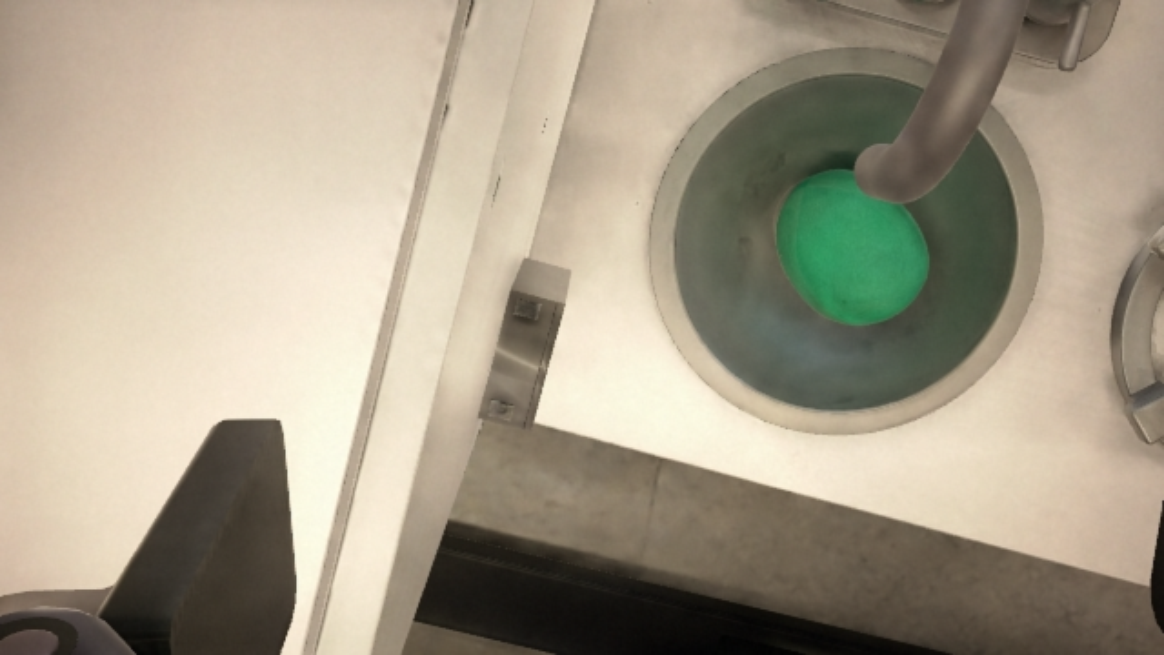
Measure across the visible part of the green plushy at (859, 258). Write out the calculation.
True size ≈ 7.2 cm
Opposite edges: (780, 207), (918, 296)
Size in the image = √((918 - 780)² + (296 - 207)²) = 164 px
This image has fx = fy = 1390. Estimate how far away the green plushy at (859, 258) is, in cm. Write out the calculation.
Depth = focal length × true size / size in the image = 1390 × 7.2 / 164 = 61.0 cm
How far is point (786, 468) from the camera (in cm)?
61.1
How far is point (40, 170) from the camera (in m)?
0.208
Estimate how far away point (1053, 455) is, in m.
0.606
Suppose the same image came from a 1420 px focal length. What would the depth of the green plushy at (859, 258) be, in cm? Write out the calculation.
Depth = focal length × true size / size in the image = 1420 × 7.2 / 164 = 62.3 cm
